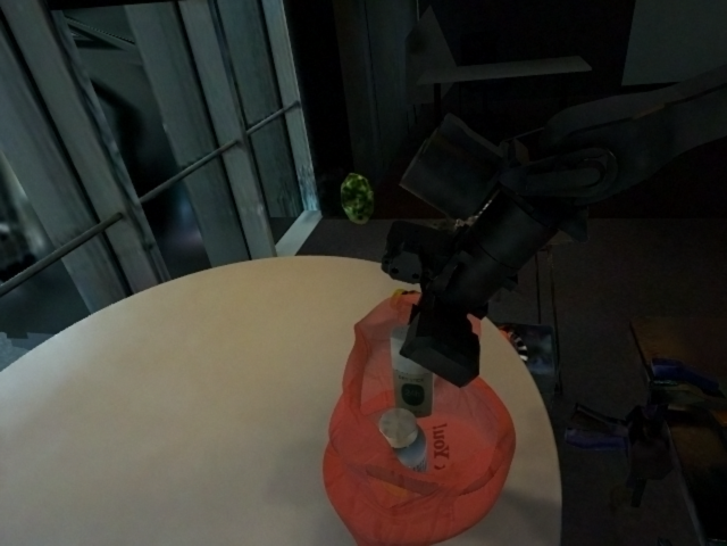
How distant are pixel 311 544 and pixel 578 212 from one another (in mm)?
417

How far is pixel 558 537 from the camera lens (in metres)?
0.447

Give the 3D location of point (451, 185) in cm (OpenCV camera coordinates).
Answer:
(6.7, -6.6, 34.4)

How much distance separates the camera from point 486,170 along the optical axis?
34.4 centimetres

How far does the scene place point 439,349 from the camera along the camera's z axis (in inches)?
13.88

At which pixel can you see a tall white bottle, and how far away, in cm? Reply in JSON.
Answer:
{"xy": [422, 394], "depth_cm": 50.5}

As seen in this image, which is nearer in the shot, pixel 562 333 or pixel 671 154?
pixel 671 154

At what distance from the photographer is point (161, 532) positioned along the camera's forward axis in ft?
1.652

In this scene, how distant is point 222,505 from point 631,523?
4.830ft

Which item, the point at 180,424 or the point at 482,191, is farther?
the point at 180,424

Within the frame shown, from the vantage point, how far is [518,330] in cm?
157.7

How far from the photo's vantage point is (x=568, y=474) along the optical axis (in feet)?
5.258

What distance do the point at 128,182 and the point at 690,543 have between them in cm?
228.6

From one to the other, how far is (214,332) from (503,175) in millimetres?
633

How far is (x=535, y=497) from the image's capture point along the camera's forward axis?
48.3cm

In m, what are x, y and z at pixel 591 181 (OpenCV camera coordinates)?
(0.153, -0.061, 0.301)

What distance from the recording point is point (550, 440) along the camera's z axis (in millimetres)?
538

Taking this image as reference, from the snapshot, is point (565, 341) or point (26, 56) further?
point (565, 341)
